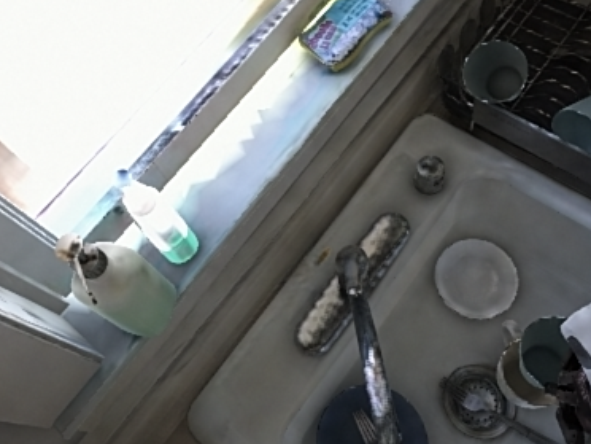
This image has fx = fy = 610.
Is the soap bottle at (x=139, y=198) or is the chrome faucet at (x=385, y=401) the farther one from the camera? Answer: The chrome faucet.
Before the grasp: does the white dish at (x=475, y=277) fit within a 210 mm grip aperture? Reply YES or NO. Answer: YES.
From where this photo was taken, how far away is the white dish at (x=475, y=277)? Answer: 1073 mm.
